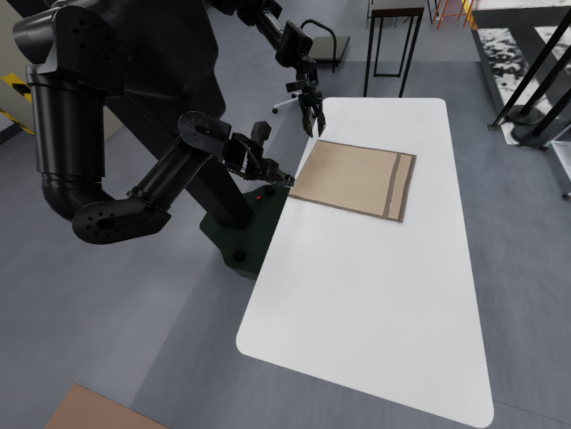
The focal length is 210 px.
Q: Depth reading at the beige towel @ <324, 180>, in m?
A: 0.806
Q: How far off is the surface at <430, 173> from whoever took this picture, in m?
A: 0.714
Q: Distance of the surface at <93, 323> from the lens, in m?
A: 1.578
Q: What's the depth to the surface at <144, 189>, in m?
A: 0.490
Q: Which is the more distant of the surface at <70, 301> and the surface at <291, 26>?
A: surface at <70, 301>
